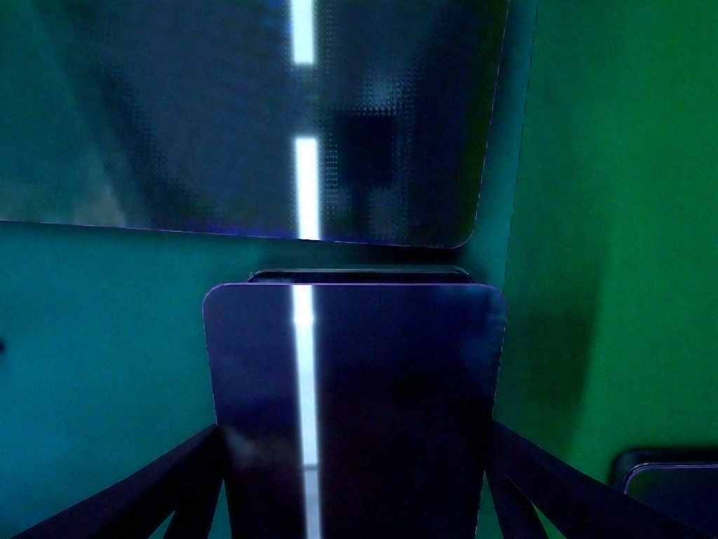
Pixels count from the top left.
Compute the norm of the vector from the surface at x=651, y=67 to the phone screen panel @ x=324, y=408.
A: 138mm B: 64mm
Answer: A: 138mm
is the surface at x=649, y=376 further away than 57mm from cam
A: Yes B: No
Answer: A: Yes
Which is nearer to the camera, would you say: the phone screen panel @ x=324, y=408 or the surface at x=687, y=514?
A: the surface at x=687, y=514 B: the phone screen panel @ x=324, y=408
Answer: B: the phone screen panel @ x=324, y=408
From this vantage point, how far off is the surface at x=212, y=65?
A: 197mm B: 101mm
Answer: B: 101mm
